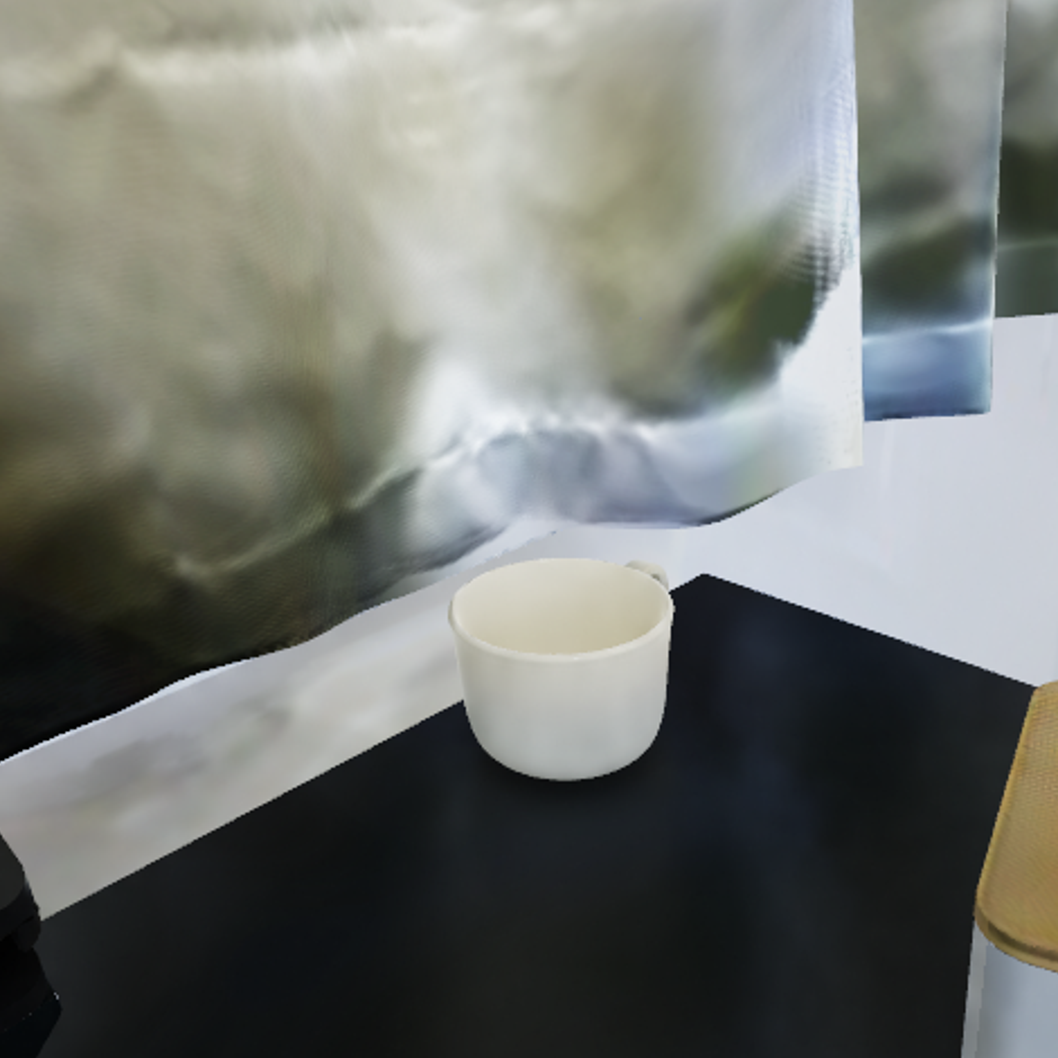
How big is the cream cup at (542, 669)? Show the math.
Real span ≈ 8.3 cm
Edge pixels: (459, 669), (668, 669)
Apparent span = 668 − 459 = 209 px
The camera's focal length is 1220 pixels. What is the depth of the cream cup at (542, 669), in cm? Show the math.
Distance from the camera = focal length × real span / apparent span = 1220 × 8.3 / 209 = 48.4 cm
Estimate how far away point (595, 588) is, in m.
0.53
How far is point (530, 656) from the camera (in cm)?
46.2
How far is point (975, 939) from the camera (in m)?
0.29
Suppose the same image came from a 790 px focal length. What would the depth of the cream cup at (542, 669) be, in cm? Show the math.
Distance from the camera = focal length × real span / apparent span = 790 × 8.3 / 209 = 31.4 cm
